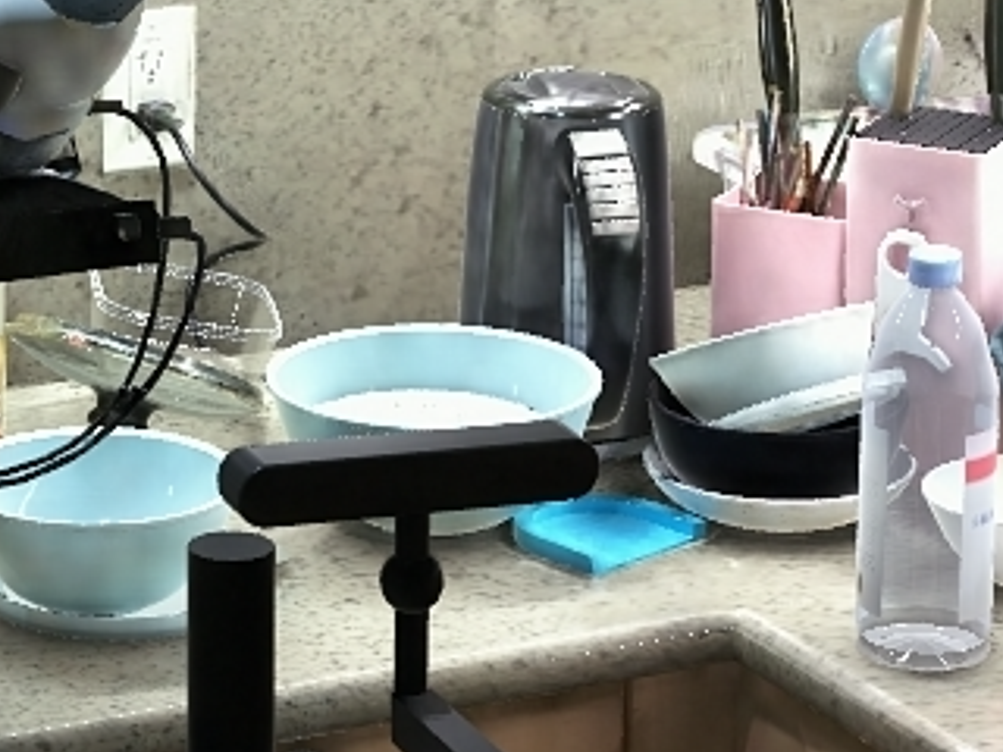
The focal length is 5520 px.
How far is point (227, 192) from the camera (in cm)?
390.7
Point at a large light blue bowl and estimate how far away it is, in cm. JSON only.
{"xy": [568, 374], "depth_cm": 363.1}
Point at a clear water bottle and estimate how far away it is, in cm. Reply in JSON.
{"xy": [948, 380], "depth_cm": 329.3}
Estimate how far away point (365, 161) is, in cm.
395.1
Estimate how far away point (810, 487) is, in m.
3.552
